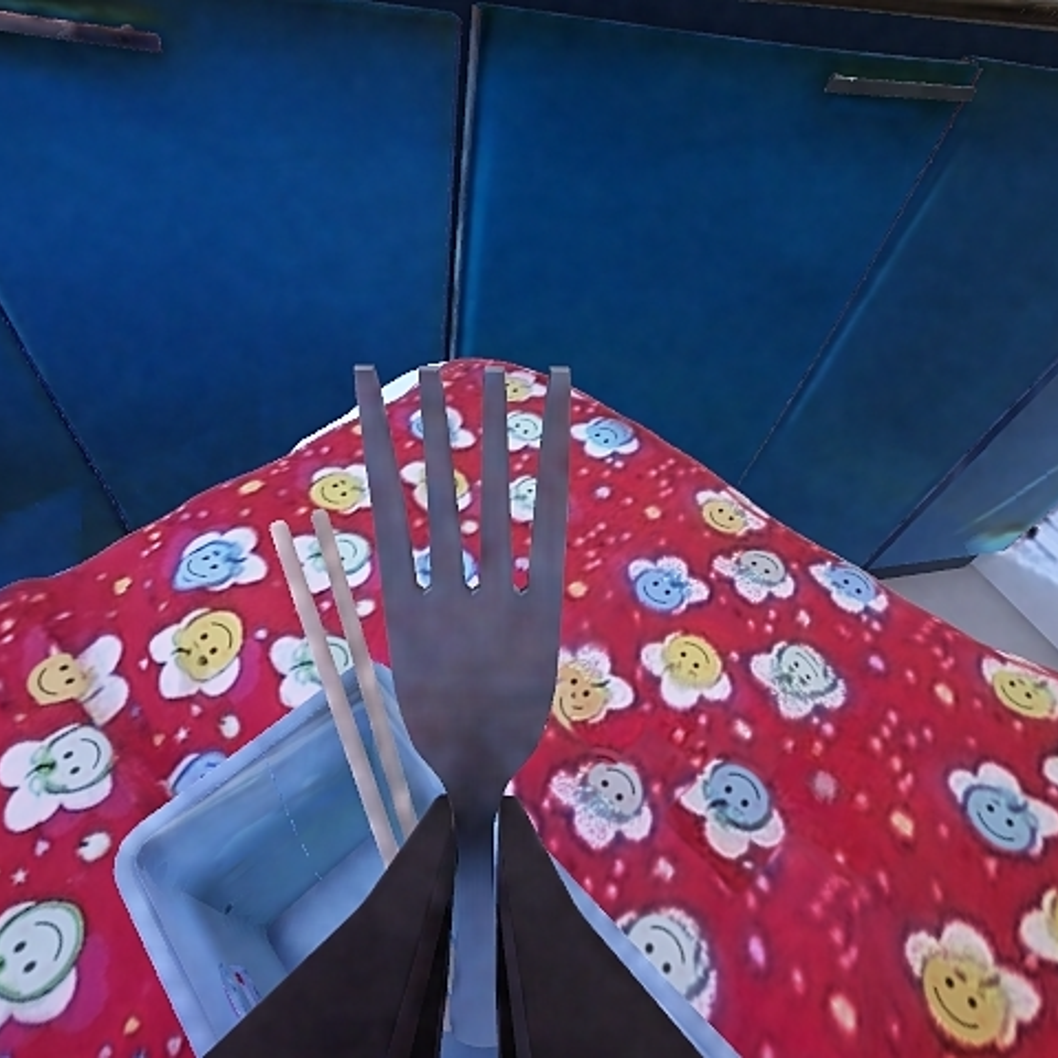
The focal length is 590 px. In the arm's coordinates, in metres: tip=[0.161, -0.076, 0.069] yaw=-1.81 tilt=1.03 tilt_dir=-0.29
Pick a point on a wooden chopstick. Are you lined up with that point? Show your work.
Wooden chopstick: at (362, 660)
Going straight down, the gripper lands at: (443, 944)
Error right in the image: about -0.027 m
Error up in the image: about 0.038 m
Image right, in the arm's axes = (cos(yaw), sin(yaw)) = (cos(-1.81), sin(-1.81)) = (-0.237, -0.972)
Image up, in the arm's axes = (-sin(yaw), cos(yaw)) = (0.972, -0.237)
Move = error right * image right + error up * image up = -0.027 * (-0.237, -0.972) + 0.038 * (0.972, -0.237) = (0.043, 0.017) m
New position = tip + move = (0.161, -0.076) + (0.043, 0.017) = (0.204, -0.059) m
Distance to move = sqrt(0.043^2 + 0.017^2) = 0.046 m
Lined up (within 0.02 m)? 0.046 >= 0.02, so no
